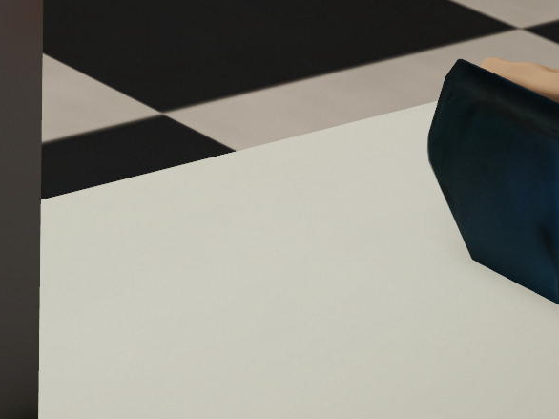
Measured from the camera, the point at column 390, row 352 is 3.8 ft away.
In this image, the depth of the point at column 225, row 368 is roughly 3.7 ft.
From the viewpoint of this photo, the point at column 478, row 241 is 4.0 ft away.
